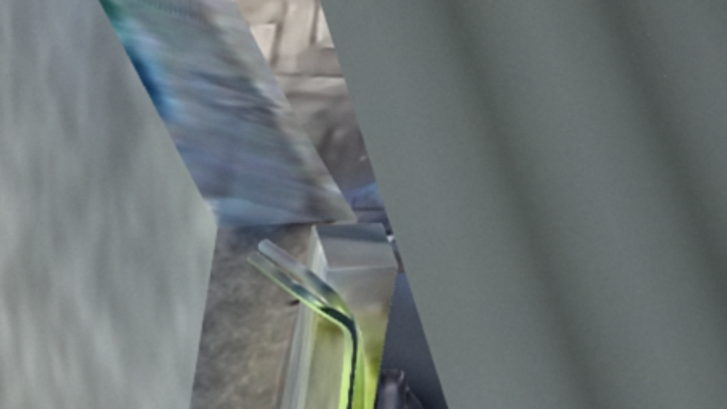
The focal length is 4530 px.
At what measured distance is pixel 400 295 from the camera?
4.139 meters

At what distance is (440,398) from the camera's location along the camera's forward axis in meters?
4.031

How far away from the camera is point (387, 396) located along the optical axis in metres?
3.873

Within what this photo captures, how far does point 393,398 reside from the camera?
152.58 inches

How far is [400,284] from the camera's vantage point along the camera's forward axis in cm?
415.2

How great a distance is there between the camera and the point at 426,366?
406.4 centimetres

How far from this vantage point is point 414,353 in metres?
4.076

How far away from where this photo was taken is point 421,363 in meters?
4.067
